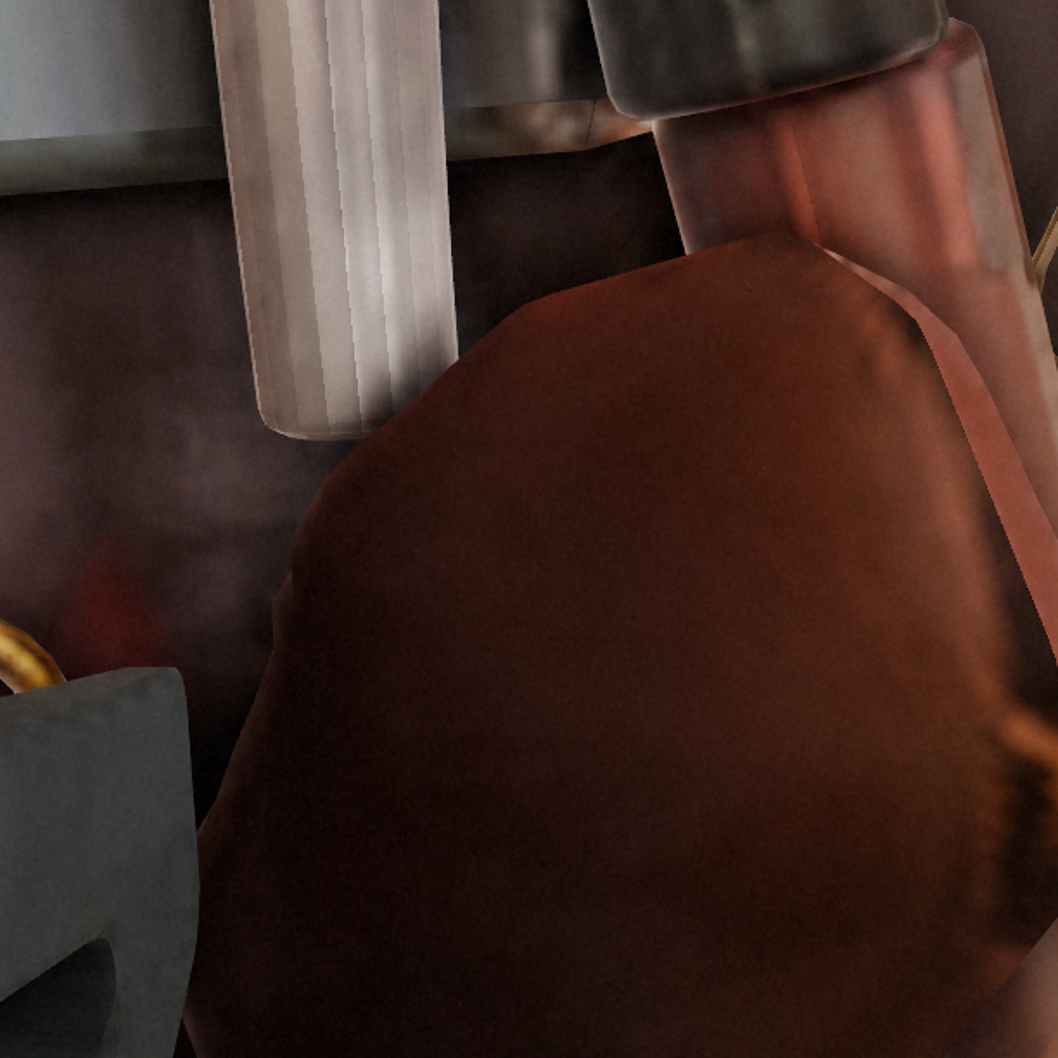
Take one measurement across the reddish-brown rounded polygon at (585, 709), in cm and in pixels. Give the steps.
Real size ≈ 4.5 cm
Opposite edges: (318, 492), (971, 1023)
Apparent size = √((971 - 318)² + (1023 - 492)²) = 842 px
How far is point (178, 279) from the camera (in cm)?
13.4
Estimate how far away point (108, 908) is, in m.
0.091
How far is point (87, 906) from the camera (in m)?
0.089
